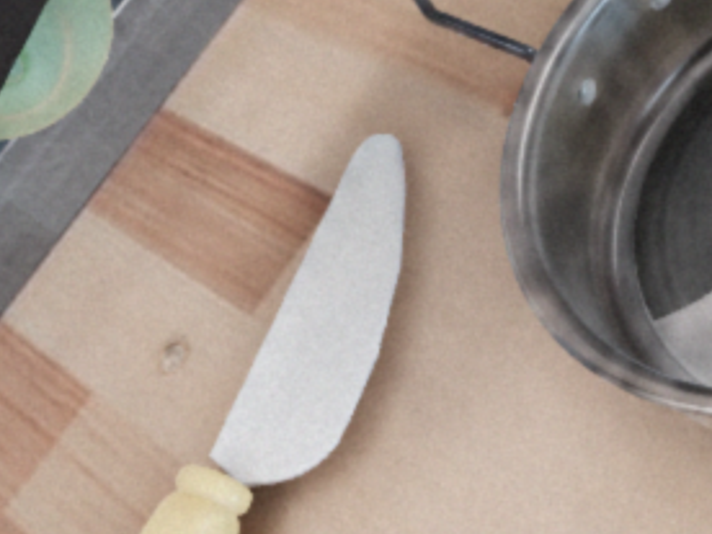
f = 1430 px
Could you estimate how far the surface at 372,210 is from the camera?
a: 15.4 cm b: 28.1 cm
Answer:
b
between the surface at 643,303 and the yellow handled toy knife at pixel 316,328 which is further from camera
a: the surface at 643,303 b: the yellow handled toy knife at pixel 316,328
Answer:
b
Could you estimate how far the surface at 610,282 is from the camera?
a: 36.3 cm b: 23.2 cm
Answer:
b
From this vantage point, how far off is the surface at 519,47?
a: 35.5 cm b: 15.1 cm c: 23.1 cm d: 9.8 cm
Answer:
c
